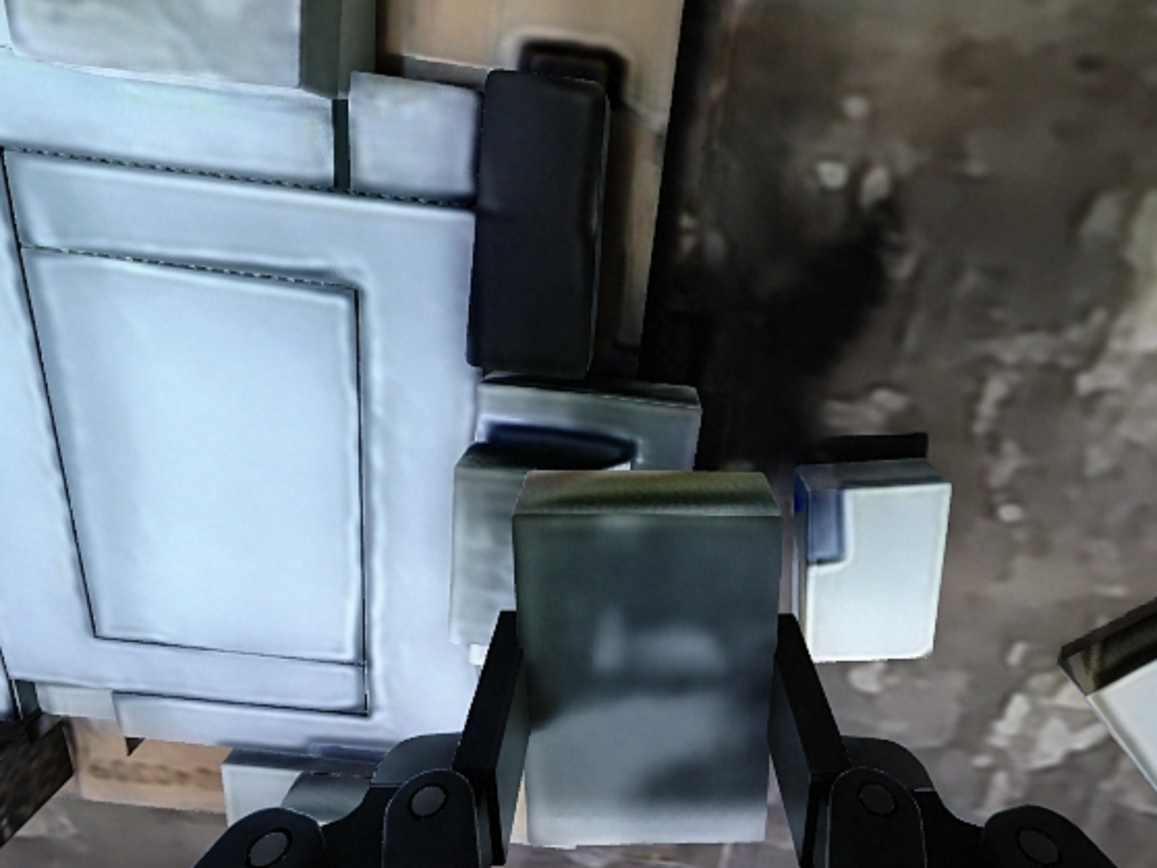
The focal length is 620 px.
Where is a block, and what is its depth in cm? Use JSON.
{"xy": [639, 572], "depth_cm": 10.9}
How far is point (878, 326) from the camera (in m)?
0.18
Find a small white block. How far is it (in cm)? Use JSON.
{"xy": [859, 525], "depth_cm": 17.9}
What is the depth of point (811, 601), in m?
0.19
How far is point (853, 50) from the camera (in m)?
0.16
